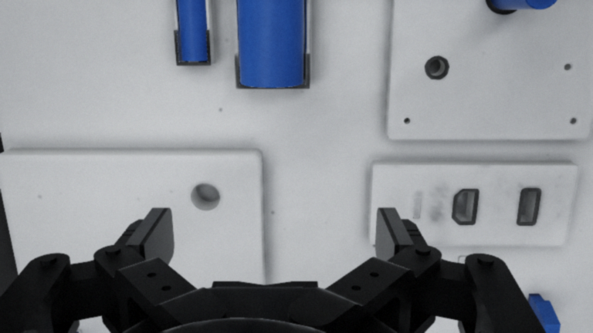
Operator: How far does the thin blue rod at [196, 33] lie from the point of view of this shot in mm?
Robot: 250mm
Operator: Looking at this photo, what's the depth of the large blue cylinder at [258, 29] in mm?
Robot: 232mm
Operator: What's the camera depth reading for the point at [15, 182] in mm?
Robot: 279mm
